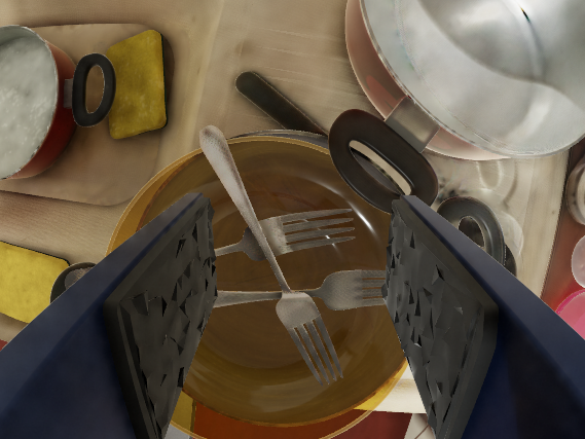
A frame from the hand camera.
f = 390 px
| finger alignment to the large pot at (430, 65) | 12.0 centimeters right, 7.4 centimeters up. |
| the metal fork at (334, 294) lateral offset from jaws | 2.1 centimeters right. |
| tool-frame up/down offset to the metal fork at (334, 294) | 8.7 centimeters down. |
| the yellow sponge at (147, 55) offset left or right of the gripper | 16.9 centimeters left. |
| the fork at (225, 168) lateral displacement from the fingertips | 4.7 centimeters left. |
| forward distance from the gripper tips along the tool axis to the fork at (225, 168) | 15.4 centimeters. |
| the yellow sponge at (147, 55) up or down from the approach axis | Up. |
